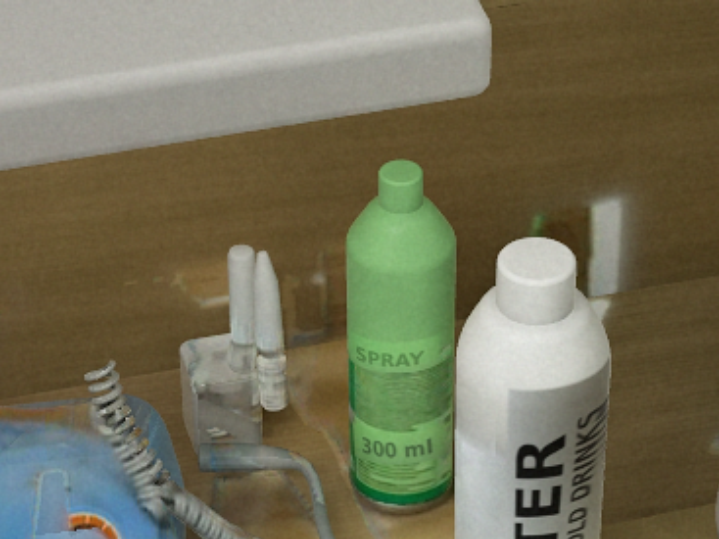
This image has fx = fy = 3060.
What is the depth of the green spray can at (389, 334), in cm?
168.7
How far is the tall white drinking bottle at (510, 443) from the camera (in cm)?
158.1
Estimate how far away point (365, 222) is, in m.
1.655
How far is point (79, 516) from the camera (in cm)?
163.6
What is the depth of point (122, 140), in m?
0.964
